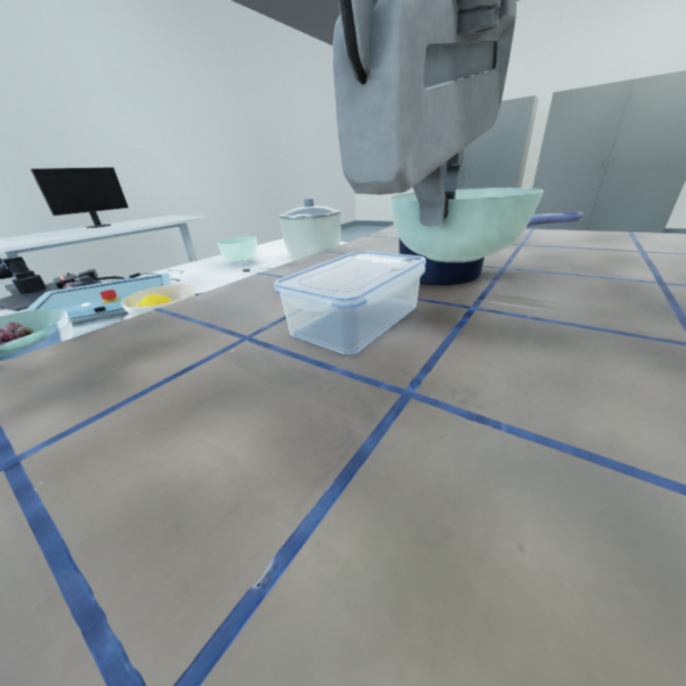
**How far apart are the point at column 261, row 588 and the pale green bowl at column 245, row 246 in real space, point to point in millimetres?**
1131 mm.

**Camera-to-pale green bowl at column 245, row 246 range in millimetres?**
1128 mm.

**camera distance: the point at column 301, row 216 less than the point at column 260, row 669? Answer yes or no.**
No.

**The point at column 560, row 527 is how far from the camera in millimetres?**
178 mm.

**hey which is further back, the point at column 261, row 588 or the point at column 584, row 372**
The point at column 584, row 372.

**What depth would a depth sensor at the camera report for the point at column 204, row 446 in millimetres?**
250 mm.

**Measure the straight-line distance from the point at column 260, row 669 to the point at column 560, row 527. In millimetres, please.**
174 mm.

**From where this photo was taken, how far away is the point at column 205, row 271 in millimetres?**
1072 mm.

